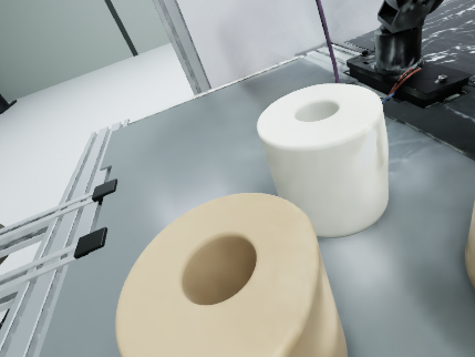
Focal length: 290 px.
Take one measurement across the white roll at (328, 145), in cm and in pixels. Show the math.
Real size ≈ 14.0 cm
Edge pixels: (309, 86), (357, 233)
Apparent size = sqrt((357 - 309)^2 + (233 - 86)^2) = 155 px
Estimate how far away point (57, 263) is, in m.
0.34
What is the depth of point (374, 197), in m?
0.24
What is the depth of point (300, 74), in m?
0.60
